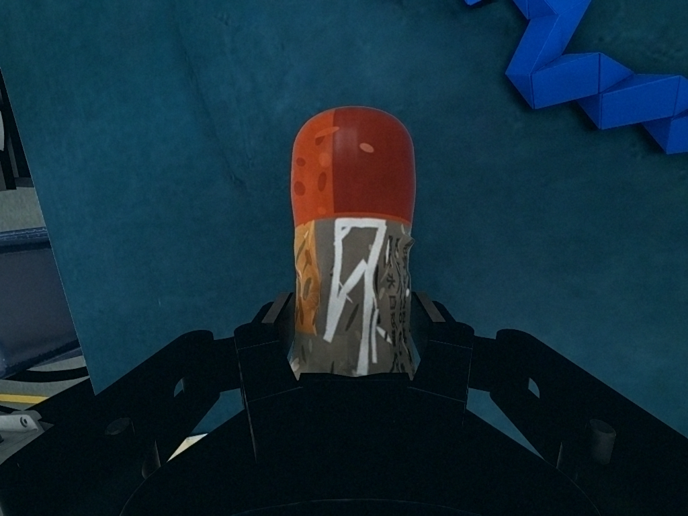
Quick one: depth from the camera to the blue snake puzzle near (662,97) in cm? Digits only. 16.9
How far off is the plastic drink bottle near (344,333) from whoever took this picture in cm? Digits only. 11.5
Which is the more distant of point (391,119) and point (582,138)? point (582,138)
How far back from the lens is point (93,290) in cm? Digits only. 37.5
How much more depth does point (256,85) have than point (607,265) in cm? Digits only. 5.3
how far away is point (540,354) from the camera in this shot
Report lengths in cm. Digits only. 9.2
